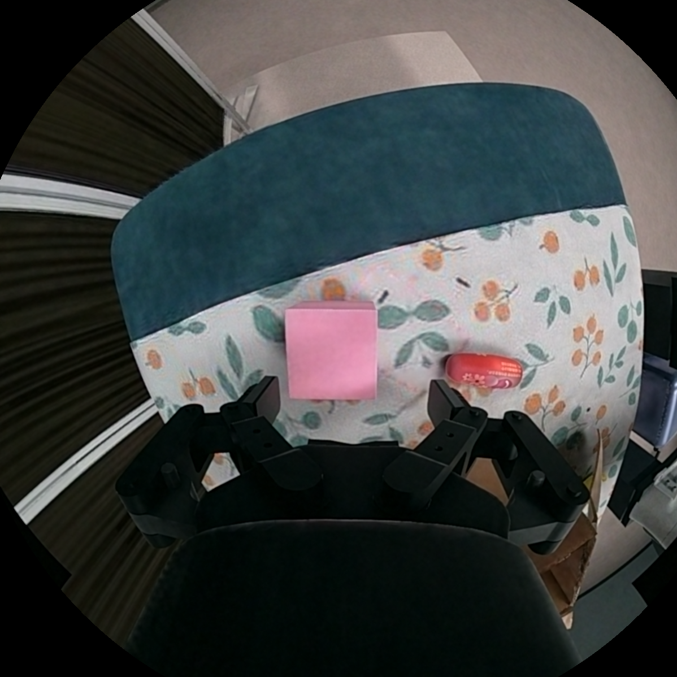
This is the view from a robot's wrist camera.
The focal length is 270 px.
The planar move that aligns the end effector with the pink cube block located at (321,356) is 24 mm to the left and 7 mm up.
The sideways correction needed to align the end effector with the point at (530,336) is 190 mm to the right.
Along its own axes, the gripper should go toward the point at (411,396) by 57 mm to the right and 56 mm down.
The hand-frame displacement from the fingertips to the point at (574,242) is 251 mm to the right, 119 mm up and 101 mm forward.
